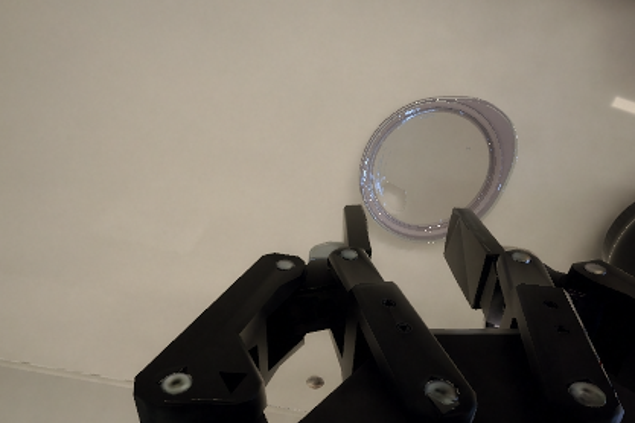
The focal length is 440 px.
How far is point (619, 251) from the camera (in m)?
0.236
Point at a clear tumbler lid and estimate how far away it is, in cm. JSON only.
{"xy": [430, 137], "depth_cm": 22.9}
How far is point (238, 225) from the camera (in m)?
0.261
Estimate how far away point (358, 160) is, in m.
0.243
